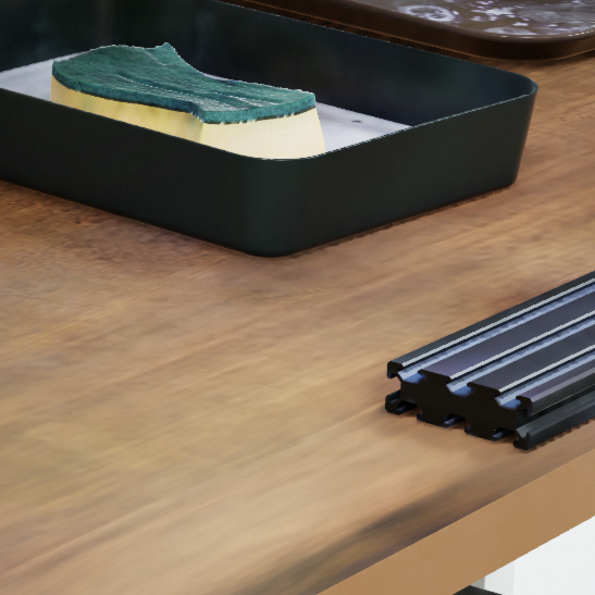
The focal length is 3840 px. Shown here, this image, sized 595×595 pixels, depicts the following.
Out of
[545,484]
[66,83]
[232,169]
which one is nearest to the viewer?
[545,484]

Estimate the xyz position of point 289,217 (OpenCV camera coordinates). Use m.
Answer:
(-0.003, -0.032, 1.515)

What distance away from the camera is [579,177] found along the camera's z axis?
1652mm

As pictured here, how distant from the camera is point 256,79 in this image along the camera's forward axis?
1.730 m

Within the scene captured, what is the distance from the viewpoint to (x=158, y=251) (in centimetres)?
153.0

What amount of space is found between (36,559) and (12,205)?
0.385 m

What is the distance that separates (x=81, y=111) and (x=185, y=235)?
6.7 cm

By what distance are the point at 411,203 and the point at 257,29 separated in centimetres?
18.5

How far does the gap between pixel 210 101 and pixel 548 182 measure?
0.491 feet

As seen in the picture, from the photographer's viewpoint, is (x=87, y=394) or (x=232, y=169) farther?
(x=232, y=169)

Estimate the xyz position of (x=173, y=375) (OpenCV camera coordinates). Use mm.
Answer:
(-45, 28, 1390)

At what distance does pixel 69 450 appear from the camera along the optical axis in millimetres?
1312

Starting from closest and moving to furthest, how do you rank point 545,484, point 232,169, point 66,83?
point 545,484, point 232,169, point 66,83

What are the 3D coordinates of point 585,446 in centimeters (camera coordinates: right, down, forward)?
(10.0, 5.2, 133.6)

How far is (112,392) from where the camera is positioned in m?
1.370

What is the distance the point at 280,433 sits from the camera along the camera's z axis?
1.337 m

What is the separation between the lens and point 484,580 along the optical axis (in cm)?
283.9

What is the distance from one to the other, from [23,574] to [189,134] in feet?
1.429

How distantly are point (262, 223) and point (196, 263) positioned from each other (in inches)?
1.21

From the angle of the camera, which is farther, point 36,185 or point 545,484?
point 36,185

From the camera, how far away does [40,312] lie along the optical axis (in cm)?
145.2

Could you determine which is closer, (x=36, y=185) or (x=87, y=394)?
(x=87, y=394)

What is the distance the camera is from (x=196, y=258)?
4.998 feet
